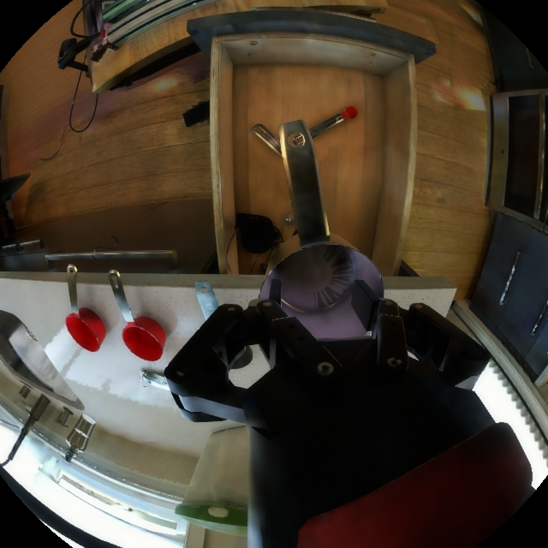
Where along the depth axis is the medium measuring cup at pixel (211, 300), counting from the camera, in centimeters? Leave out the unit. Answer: 23.0
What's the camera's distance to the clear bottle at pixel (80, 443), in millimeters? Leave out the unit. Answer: 410
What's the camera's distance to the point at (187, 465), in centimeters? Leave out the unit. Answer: 51.6
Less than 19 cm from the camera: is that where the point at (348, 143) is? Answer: No.
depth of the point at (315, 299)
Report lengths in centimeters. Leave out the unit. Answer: 19.7
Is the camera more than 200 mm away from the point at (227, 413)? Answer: No.
